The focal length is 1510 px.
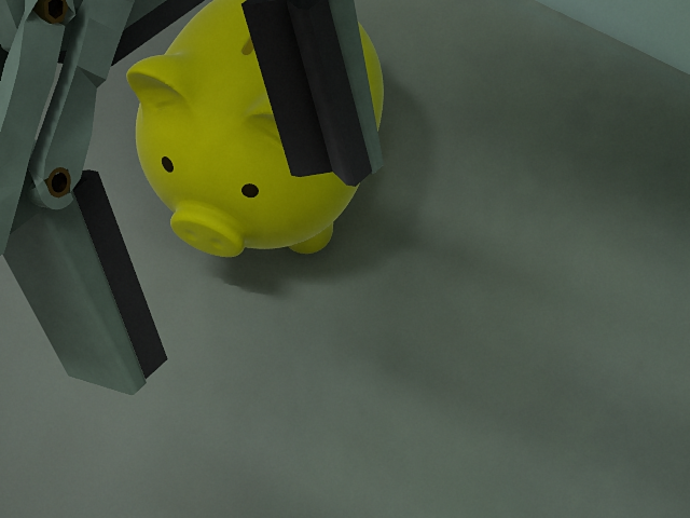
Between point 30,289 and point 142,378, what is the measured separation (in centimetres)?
3.1

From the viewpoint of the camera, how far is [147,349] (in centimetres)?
33.1

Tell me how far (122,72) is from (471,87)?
6.10 inches

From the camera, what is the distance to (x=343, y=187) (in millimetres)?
573

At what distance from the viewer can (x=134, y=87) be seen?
56.0cm

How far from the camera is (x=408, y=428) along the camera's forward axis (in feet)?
1.912

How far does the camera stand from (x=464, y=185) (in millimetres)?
631

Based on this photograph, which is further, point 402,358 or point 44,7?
point 402,358

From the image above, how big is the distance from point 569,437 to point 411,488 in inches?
2.50

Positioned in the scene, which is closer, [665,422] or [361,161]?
[361,161]

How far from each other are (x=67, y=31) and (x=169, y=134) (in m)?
0.262

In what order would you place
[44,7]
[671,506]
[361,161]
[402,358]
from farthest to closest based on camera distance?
1. [402,358]
2. [671,506]
3. [361,161]
4. [44,7]

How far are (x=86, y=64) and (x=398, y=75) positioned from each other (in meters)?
0.373

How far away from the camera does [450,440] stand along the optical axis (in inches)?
22.80

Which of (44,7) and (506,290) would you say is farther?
(506,290)

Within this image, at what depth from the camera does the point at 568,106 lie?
64.4 cm

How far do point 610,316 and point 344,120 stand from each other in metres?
0.255

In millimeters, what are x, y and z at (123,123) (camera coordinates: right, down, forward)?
(-97, -59, 659)

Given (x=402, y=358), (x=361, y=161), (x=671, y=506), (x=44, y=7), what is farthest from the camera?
(x=402, y=358)

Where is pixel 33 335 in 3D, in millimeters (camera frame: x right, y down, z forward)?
(-126, 31, 615)

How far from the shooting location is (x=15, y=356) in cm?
61.1

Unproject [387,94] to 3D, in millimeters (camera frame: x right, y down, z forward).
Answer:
(18, -71, 655)

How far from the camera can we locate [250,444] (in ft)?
1.919
